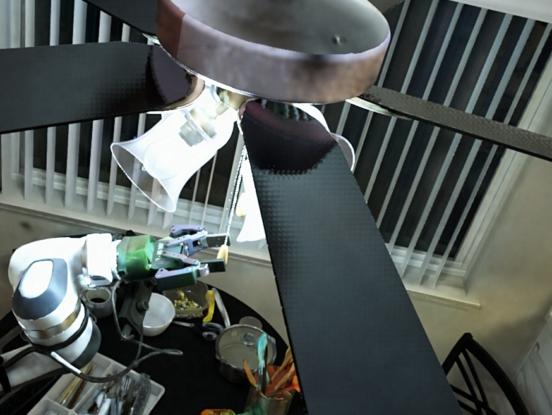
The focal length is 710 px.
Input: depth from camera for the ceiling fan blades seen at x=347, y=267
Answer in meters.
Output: 0.65 m.
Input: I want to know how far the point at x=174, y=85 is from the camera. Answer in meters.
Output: 0.85 m.
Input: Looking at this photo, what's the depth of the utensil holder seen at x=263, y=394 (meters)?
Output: 2.19 m.
